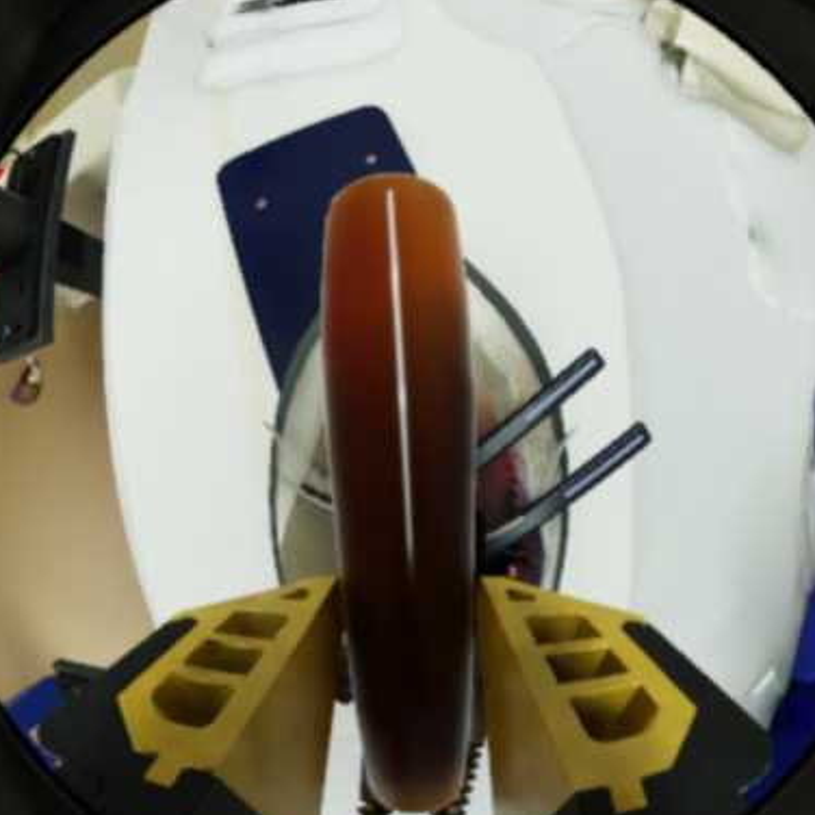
**Question:** Find the left/right offset of the folded white cloth at x=313, y=33 relative to the tips of the gripper. In millimeters, please. Answer in a sentence.
**Answer:** The arm's lateral step to align the jaws with the folded white cloth at x=313, y=33 is 77 mm to the left.

**Question:** Would the folded white cloth at x=313, y=33 remain out ahead of the end effector after it moves 100 mm forward? (yes/no)
**Answer:** Yes.

